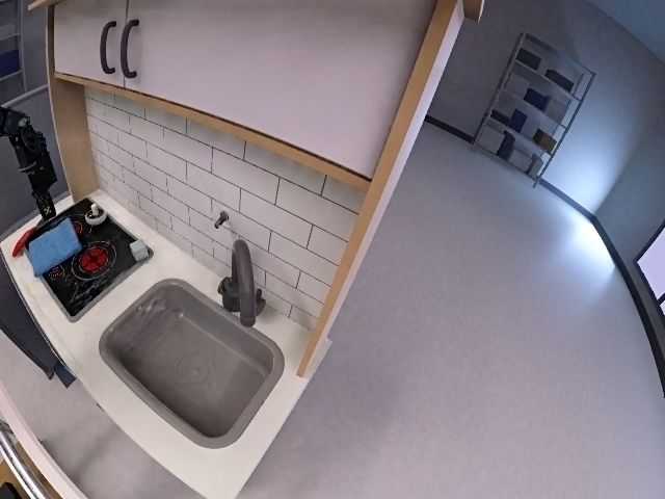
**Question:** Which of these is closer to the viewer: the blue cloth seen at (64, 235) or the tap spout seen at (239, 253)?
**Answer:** The tap spout.

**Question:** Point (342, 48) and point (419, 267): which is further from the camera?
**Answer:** Point (419, 267).

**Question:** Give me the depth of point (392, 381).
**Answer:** 95.8 cm.

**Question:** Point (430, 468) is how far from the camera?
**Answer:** 73.7 cm.

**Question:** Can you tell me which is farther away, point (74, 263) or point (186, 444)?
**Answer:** Point (74, 263).

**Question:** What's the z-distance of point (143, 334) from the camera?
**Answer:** 40.4 cm.

